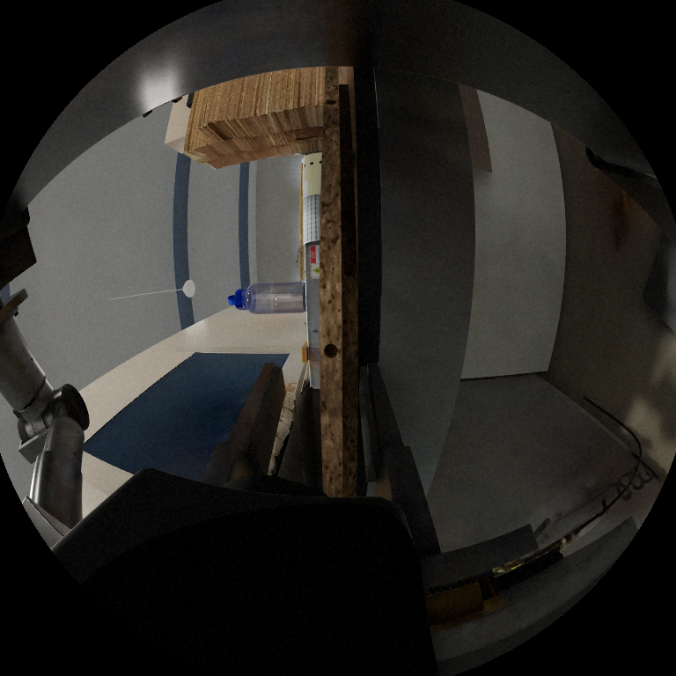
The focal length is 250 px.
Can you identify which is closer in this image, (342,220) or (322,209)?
(322,209)

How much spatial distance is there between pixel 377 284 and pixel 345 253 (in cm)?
2.3

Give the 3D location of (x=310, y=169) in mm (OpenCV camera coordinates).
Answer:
(-74, -453, 551)

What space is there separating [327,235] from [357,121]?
0.076m

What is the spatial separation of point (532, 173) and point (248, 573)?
1.155 metres

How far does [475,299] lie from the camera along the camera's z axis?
2.436 feet

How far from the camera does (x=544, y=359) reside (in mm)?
812

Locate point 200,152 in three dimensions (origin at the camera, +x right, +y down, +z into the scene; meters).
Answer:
(-0.352, -0.474, 0.433)

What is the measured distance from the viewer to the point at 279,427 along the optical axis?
581 mm

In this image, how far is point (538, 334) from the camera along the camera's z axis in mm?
778

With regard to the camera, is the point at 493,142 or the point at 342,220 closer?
the point at 342,220

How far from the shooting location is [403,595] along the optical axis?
0.036 feet

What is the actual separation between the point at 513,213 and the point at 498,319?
400mm

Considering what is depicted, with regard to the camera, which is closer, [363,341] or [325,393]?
[325,393]

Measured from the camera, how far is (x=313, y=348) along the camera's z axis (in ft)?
2.478

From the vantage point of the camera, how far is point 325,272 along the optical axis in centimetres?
9.0

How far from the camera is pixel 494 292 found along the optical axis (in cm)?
73.3
